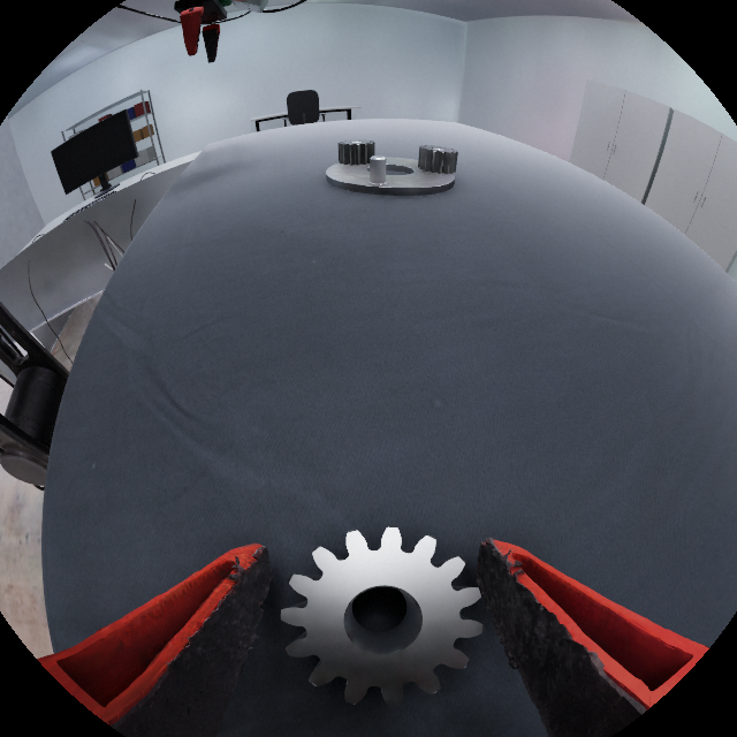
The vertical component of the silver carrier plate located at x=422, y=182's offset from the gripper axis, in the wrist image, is 23 cm up.
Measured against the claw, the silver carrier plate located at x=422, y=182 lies right.
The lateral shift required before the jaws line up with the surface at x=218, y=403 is 6 cm left.
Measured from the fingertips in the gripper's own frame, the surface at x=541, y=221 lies 16 cm right, 19 cm up and 16 cm forward.
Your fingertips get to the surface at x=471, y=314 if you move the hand 5 cm right, 8 cm up and 8 cm forward.
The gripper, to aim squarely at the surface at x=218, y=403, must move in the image up.
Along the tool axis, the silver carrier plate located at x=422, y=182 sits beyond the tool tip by 18 cm.
